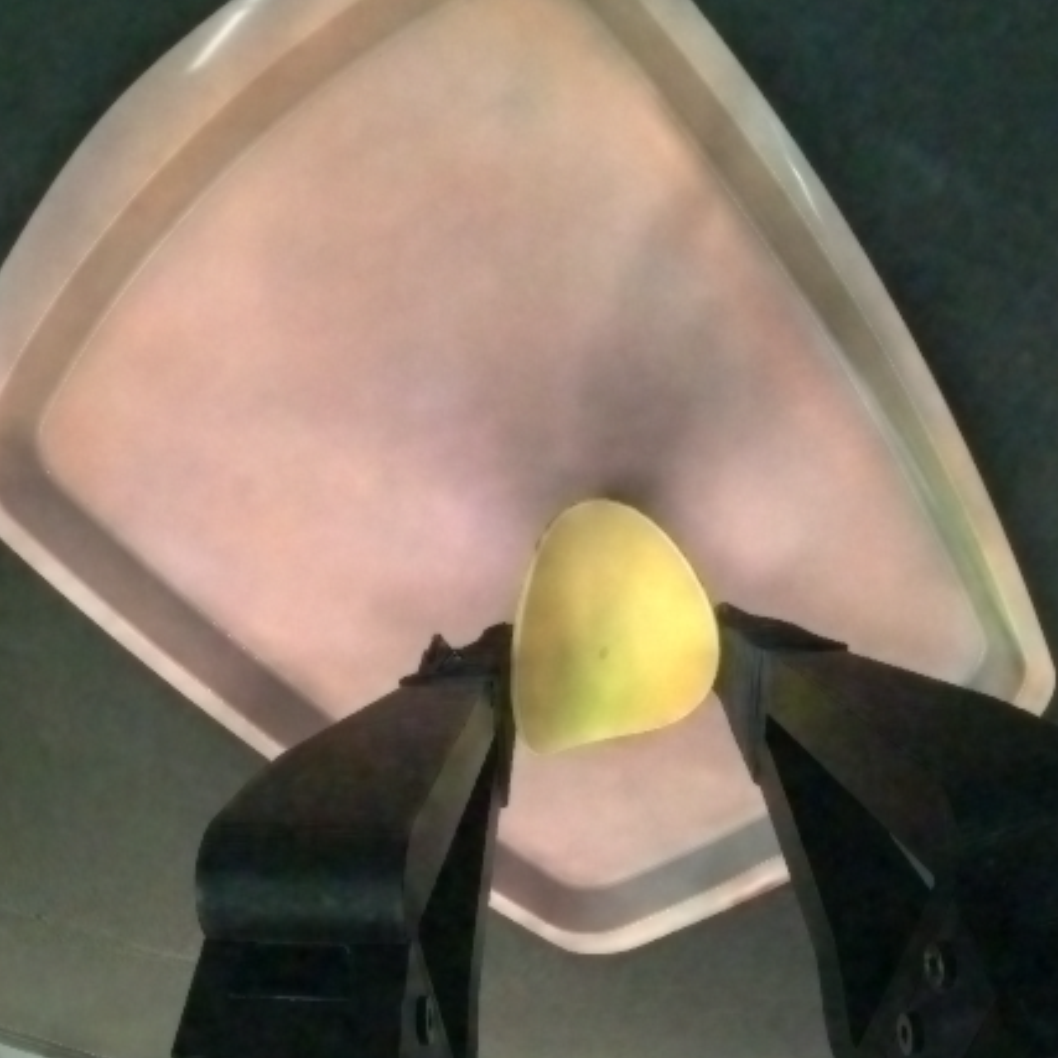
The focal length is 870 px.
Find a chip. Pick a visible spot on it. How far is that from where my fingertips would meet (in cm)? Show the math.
Where the fingertips would meet: at (613, 630), depth ≈ 14.6 cm
Chip: at (605, 590), depth ≈ 13.6 cm
Ahead = object depth - fingertip depth = 13.6 - 14.6 = -1.0 cm
Right of the fingertips ≈ -0.2 cm
Down from the fingertips ≈ -0.6 cm
Distance = √(ahead² + right² + down²) = √((-1.0)² + (-0.2)² + (-0.6)²) = 1.2 cm
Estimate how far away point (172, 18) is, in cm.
10.3
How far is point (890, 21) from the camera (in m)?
0.11
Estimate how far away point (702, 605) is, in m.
0.14
